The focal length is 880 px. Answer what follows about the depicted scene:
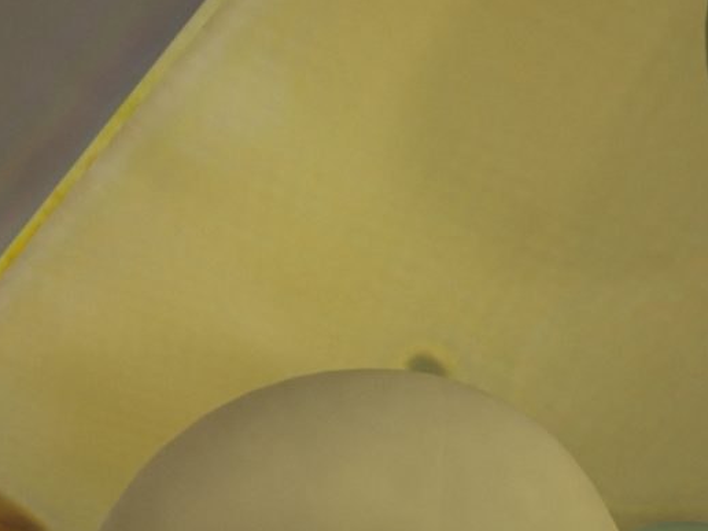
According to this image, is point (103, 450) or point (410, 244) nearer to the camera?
point (410, 244)

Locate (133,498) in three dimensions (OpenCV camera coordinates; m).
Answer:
(-0.022, 0.024, 0.090)

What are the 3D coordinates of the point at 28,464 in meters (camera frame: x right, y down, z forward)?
(-0.063, 0.039, 0.174)

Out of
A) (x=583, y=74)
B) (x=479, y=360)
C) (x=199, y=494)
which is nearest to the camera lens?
(x=199, y=494)

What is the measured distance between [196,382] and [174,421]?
0.011 meters

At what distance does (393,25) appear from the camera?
0.401 feet

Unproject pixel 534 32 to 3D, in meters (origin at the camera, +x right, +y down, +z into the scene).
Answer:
(0.025, -0.032, 0.121)

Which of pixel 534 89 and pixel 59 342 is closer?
pixel 534 89

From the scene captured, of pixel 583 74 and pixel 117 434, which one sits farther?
pixel 117 434

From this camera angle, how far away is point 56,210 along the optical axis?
0.143 m

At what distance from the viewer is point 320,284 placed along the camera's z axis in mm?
146

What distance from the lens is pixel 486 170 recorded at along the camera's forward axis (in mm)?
132

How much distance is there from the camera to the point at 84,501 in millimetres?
178

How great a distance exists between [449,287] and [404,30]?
4.3cm

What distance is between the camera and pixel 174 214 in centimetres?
14.2

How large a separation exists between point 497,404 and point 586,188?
0.146 ft

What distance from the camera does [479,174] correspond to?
133mm

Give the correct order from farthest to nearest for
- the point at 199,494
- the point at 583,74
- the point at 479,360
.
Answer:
the point at 479,360, the point at 583,74, the point at 199,494

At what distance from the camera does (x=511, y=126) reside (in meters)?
0.128

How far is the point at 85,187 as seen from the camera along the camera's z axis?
0.141 m

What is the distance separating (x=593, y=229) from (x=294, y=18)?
5.5 cm

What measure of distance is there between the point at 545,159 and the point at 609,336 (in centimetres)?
3.5

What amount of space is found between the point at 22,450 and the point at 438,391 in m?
0.106
